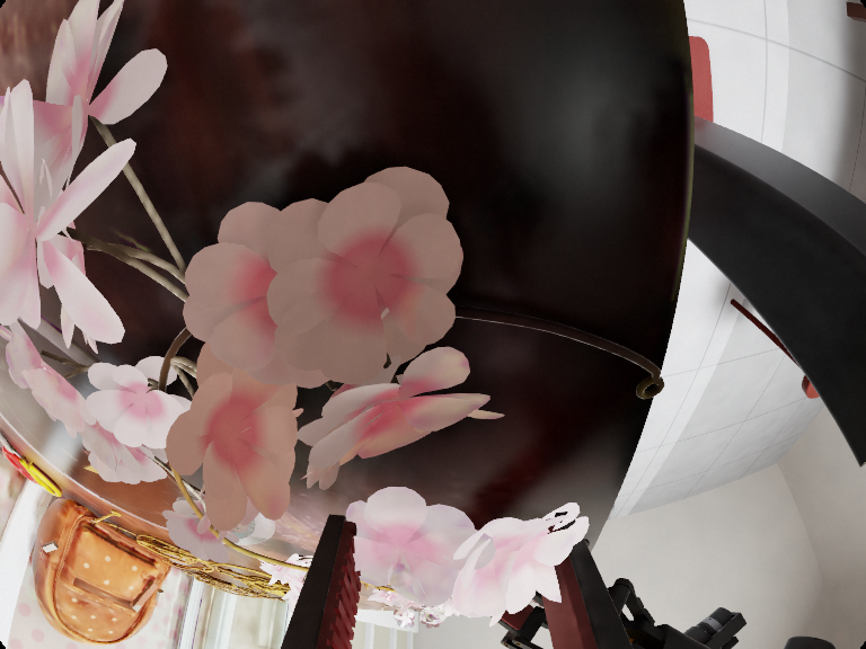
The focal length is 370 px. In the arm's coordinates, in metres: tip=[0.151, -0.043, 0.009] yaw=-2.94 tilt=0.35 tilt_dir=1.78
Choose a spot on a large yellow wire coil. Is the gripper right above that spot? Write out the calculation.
Large yellow wire coil: pixel (254, 580)
Where the gripper would land: (447, 428)
Offset right in the image ≈ -0.220 m
Offset up in the image ≈ -0.347 m
Image right, in the arm's axes = (cos(yaw), sin(yaw)) = (cos(-2.94), sin(-2.94)) = (-0.980, -0.200)
Image up, in the arm's axes = (-sin(yaw), cos(yaw)) = (0.200, -0.980)
Move = offset right × image right + offset up × image up = -0.220 × (-0.980, -0.200) + (-0.347) × (0.200, -0.980) = (0.146, 0.384) m
New position = tip + move = (0.151, -0.043) + (0.146, 0.384) = (0.297, 0.341) m
Distance to move = √(0.146² + 0.384²) = 0.411 m
Lined up (within 0.02 m)? 0.411 ≥ 0.02, so no
